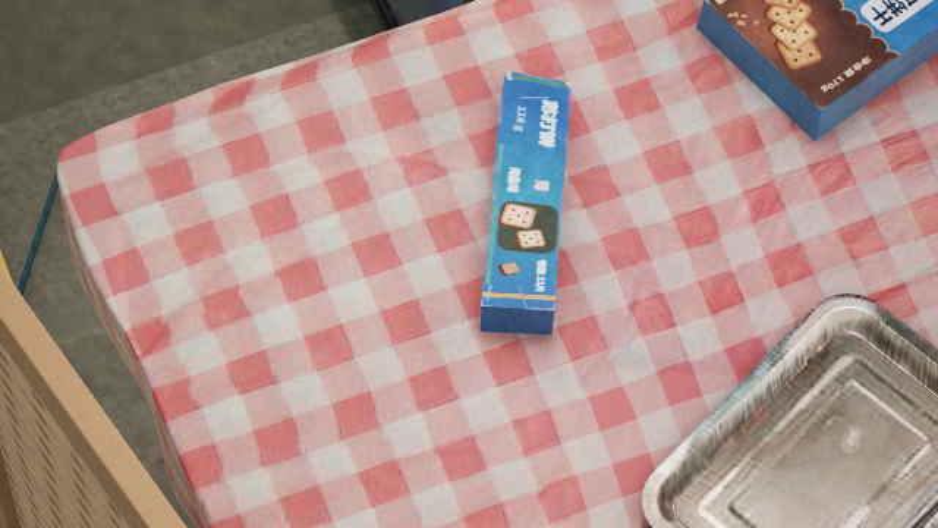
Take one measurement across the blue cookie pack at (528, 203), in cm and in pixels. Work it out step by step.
Actual size ≈ 5.4 cm
Opposite edges: (491, 201), (561, 206)
Size in the image = √((561 - 491)² + (206 - 201)²) = 70 px
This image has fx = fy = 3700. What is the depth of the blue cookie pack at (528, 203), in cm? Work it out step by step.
Distance = focal length × actual size / size in the image = 3700 × 5.4 / 70 = 285.4 cm
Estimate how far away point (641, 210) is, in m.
2.888
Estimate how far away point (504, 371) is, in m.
2.818
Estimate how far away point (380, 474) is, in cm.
277.4
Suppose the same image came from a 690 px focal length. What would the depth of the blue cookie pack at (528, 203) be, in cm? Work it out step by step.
Distance = focal length × actual size / size in the image = 690 × 5.4 / 70 = 53.2 cm
